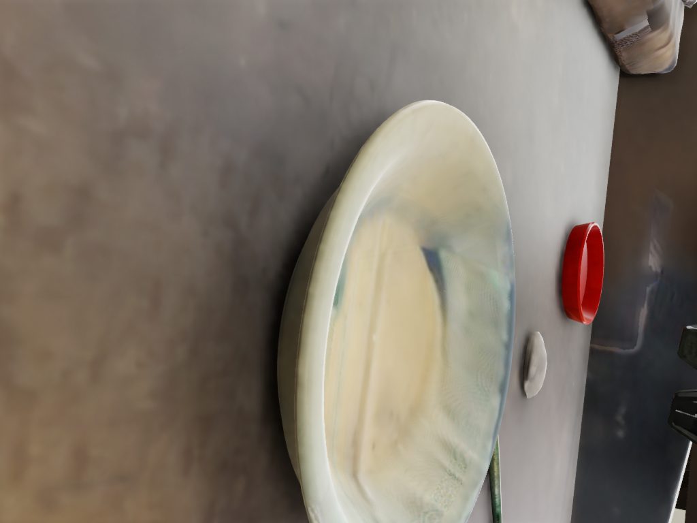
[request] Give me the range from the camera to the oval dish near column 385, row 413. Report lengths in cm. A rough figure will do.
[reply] around 21 centimeters
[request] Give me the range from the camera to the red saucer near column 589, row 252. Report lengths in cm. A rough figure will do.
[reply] around 42 centimeters
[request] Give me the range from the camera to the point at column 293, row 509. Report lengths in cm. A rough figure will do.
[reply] around 19 centimeters
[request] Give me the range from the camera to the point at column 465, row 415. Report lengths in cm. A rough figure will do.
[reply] around 24 centimeters
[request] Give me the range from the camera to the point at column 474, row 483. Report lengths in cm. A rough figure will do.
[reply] around 23 centimeters
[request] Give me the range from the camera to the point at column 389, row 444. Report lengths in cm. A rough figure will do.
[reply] around 22 centimeters
